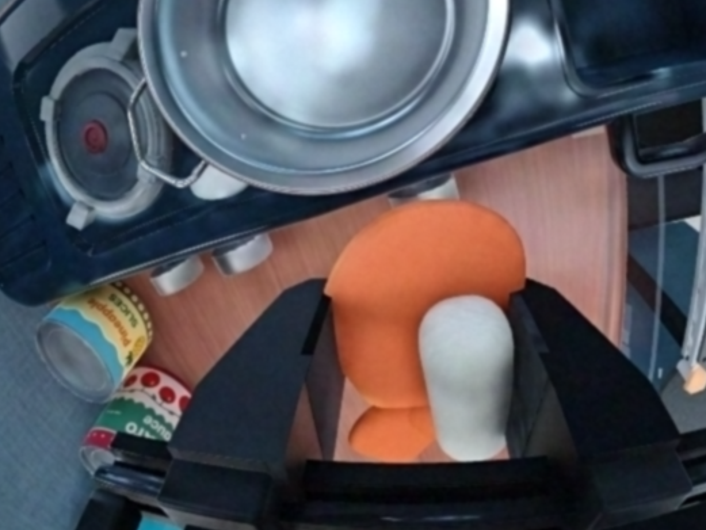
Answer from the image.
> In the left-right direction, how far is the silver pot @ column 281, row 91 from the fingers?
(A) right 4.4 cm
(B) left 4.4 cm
(B) left 4.4 cm
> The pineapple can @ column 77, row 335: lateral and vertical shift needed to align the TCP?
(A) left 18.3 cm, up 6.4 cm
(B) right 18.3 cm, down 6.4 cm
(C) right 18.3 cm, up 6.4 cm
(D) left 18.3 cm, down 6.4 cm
(D) left 18.3 cm, down 6.4 cm
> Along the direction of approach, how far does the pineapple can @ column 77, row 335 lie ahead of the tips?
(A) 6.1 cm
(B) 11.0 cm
(A) 6.1 cm
